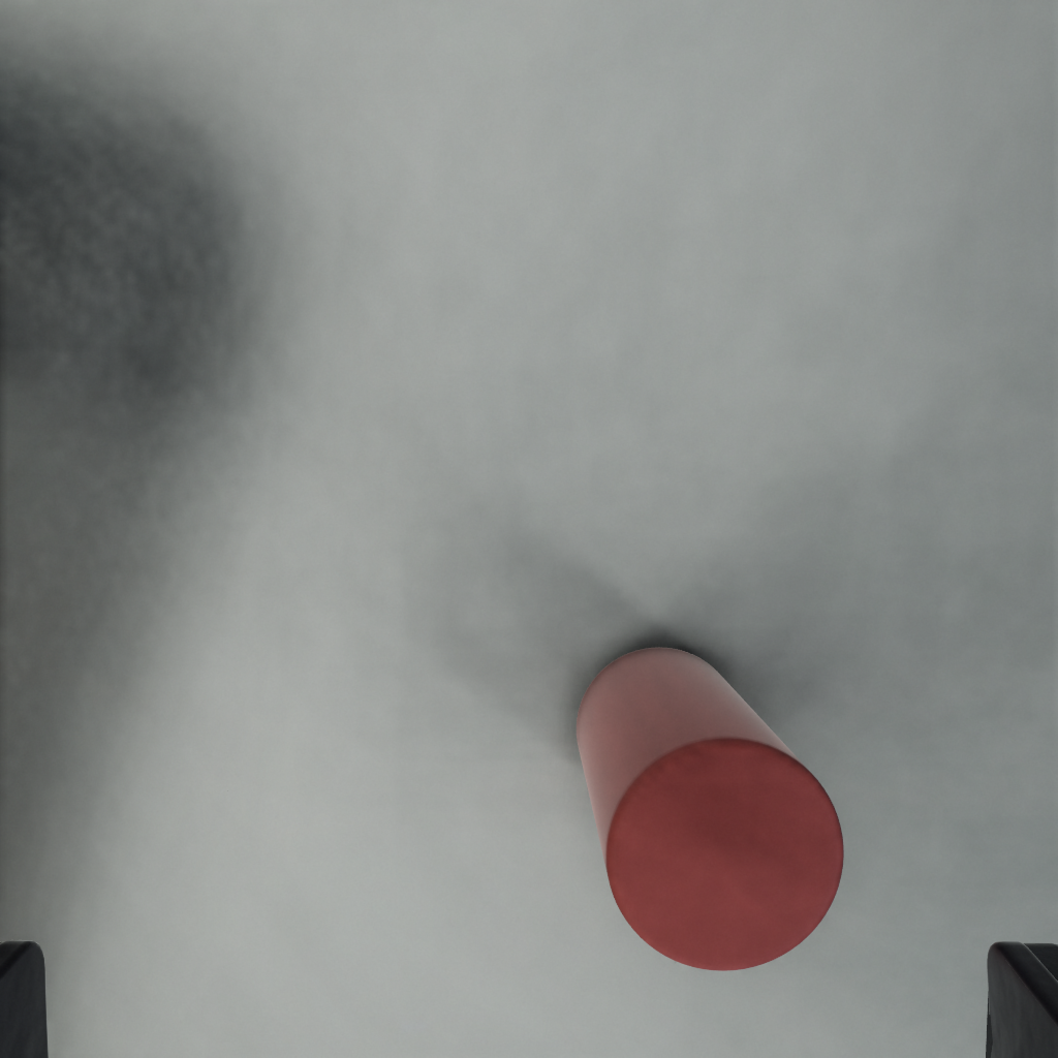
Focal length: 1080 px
**What's the depth to the red cylinder?**
about 13 cm

**need width of the red cylinder**
about 3 cm

